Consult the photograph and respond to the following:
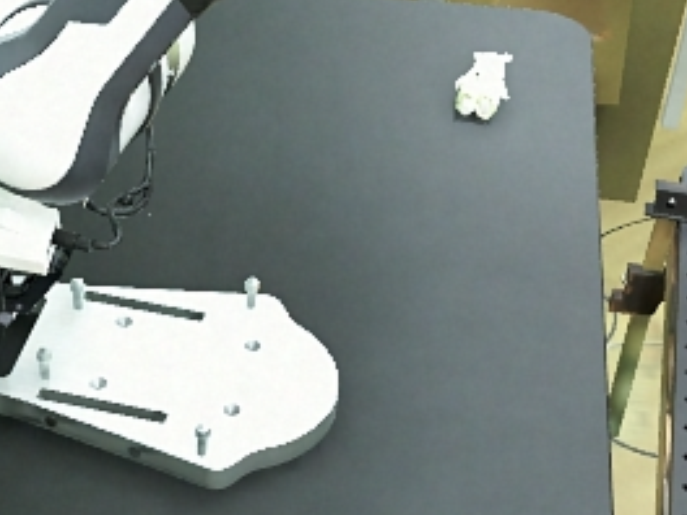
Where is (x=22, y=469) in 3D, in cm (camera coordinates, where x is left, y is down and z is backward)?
(22.5, 14.8, -98.6)

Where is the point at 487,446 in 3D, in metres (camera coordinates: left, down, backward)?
(-0.103, 0.136, -1.034)

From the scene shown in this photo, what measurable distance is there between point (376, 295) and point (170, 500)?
0.276 meters

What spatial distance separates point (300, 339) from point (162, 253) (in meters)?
0.174

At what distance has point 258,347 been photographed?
1.070m

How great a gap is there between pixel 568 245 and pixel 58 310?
43.5 cm

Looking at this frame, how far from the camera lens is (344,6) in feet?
5.059

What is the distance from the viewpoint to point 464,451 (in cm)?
102.8

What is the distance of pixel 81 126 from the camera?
2.522ft

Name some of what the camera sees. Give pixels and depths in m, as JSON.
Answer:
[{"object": "white plate", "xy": [186, 420], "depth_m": 1.002}]

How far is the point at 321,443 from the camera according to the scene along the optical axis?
102.5 centimetres

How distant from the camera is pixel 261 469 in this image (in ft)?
3.284

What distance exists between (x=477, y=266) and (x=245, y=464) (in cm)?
30.9

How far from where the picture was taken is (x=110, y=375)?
1029 millimetres

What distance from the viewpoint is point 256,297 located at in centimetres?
111.2
